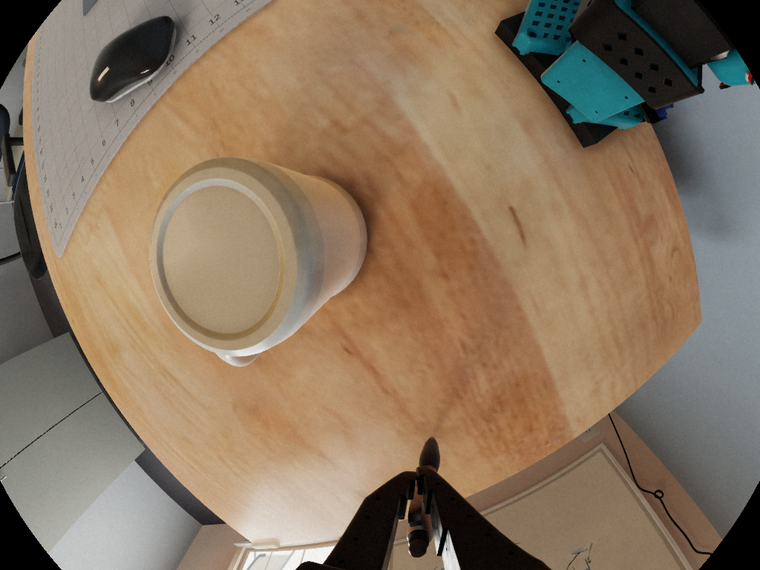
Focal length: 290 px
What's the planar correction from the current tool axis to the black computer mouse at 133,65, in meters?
0.197 m to the left and 0.248 m up, roughly.
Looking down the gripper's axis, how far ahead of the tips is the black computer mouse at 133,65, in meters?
Close to 0.046 m.
